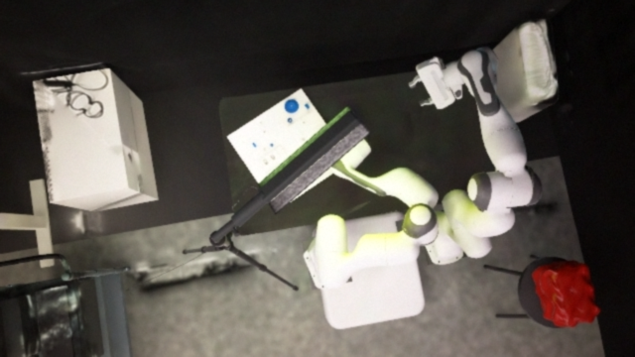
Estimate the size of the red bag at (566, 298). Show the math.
Physical span ≈ 28.9 cm
Edges: (557, 261), (574, 326)
Span in pixels = √((574 - 557)² + (326 - 261)²) = 67 px
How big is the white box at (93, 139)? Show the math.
Physical span ≈ 72.9 cm
Edges: (82, 72), (105, 210)
Span in pixels = √((105 - 82)² + (210 - 72)²) = 140 px
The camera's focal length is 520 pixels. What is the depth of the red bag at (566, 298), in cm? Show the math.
Distance = focal length · physical span / span in pixels = 520 · 28.9 / 67 = 224.3 cm
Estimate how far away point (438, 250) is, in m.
2.13
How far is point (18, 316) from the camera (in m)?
1.97
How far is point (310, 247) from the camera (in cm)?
213.6
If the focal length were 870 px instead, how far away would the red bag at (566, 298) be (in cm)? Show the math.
Distance = focal length · physical span / span in pixels = 870 · 28.9 / 67 = 375.3 cm
